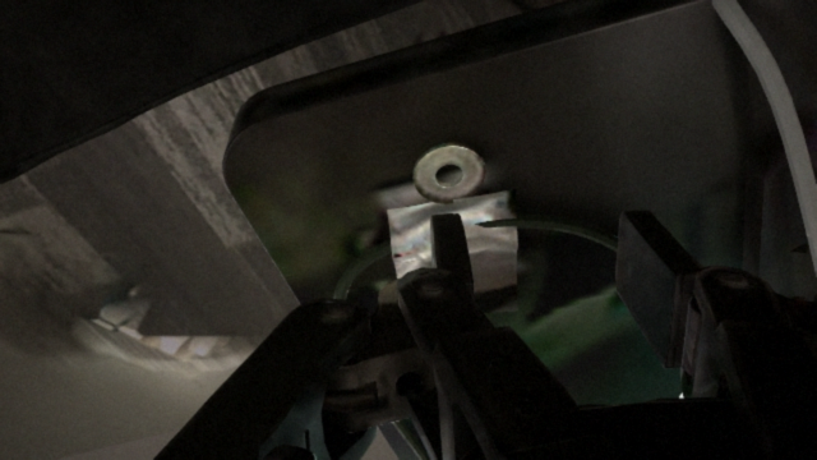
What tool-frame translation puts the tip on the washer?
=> Left: 1.3 centimeters, then up: 0.8 centimeters, then forward: 3.5 centimeters
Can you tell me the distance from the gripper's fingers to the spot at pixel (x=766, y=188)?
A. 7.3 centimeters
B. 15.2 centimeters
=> A
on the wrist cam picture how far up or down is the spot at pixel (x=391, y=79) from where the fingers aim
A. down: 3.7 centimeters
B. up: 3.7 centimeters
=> B
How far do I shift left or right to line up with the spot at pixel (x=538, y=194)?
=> Right: 0.9 centimeters
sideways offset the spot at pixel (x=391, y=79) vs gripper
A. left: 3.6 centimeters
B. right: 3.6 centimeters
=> A
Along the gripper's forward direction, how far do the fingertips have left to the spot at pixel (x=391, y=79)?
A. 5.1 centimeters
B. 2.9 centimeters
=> B
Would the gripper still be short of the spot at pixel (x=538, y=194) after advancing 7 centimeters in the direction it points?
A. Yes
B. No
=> B
